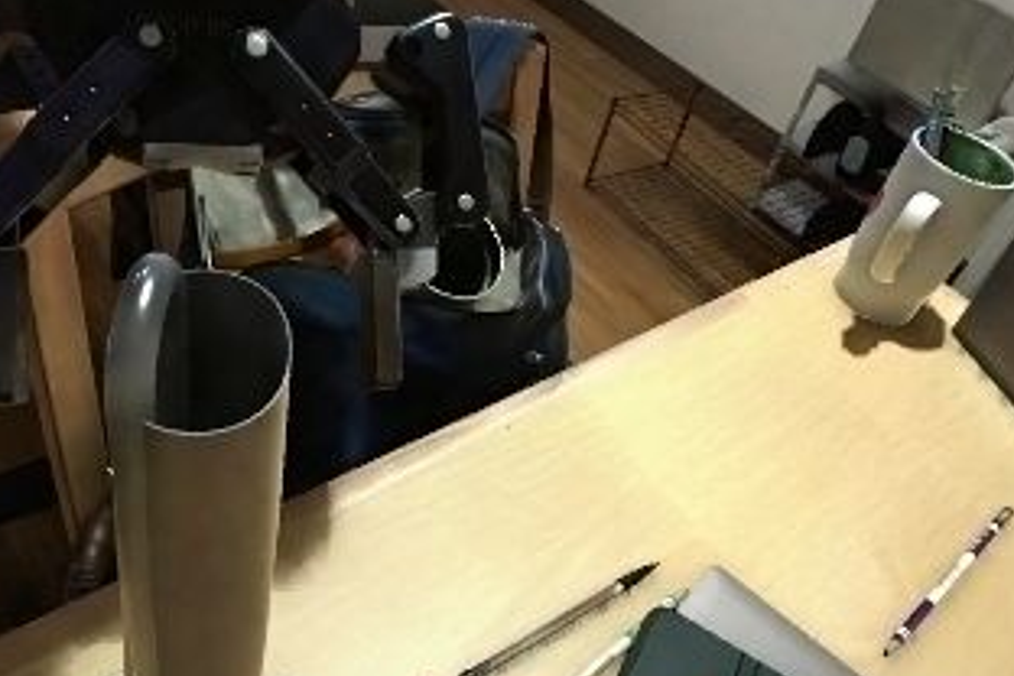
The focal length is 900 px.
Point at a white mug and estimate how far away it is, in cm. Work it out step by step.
Position in the image: (944, 219)
Edges: (852, 311), (981, 140)
Size in the image = sqrt((981 - 852)**2 + (311 - 140)**2) = 214 px
Actual size ~ 16.9 cm
Depth = focal length * actual size / size in the image = 900 * 16.9 / 214 = 71.1 cm
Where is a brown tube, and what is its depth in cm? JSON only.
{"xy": [219, 658], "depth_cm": 25.5}
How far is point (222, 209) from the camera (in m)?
0.64
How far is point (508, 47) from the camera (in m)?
0.74
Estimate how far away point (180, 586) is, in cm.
22.3
